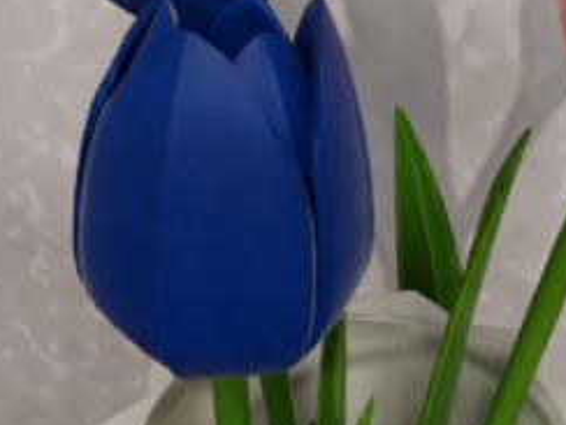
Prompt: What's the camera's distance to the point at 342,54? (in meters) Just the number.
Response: 0.149

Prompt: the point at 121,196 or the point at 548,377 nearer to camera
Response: point at 121,196

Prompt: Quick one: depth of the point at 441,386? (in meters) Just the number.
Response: 0.197

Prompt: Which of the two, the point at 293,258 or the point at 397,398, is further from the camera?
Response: point at 397,398

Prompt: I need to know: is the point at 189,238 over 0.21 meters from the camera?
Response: No

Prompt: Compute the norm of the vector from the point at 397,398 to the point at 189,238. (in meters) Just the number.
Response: 0.085

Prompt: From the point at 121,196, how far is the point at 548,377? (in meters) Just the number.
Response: 0.082

